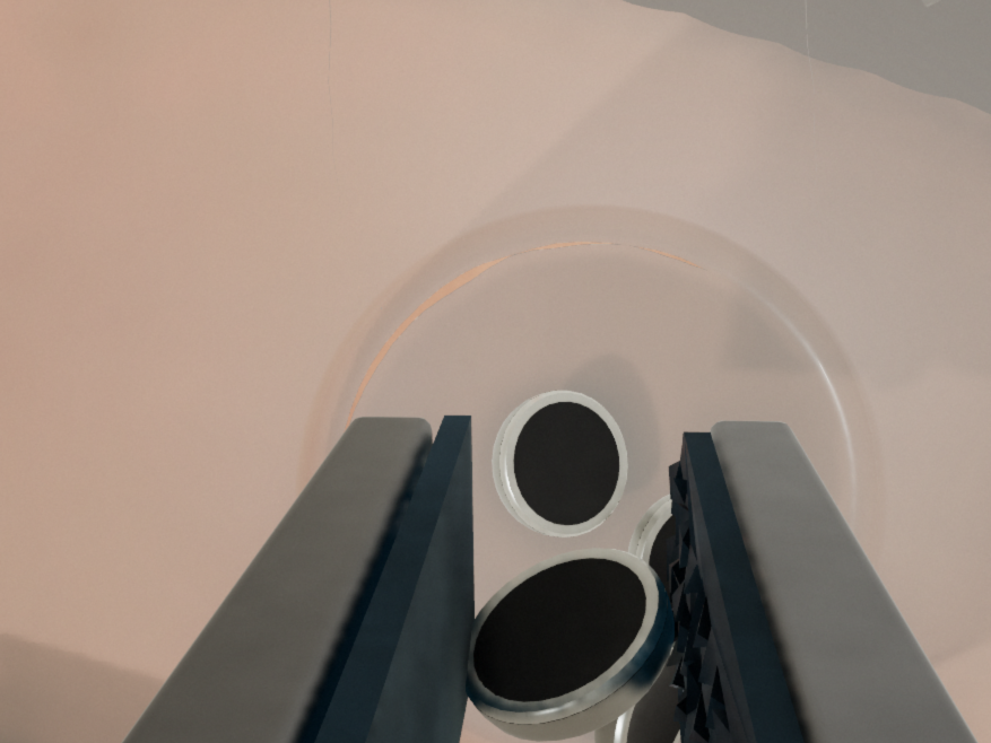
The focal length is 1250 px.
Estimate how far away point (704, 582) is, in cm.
7.0
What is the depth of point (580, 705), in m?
0.085
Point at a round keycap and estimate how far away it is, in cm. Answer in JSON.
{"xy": [549, 438], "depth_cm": 13.9}
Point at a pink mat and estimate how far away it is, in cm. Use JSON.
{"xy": [450, 288], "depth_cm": 14.9}
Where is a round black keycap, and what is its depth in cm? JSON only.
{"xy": [577, 622], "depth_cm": 9.2}
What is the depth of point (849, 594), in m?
0.064
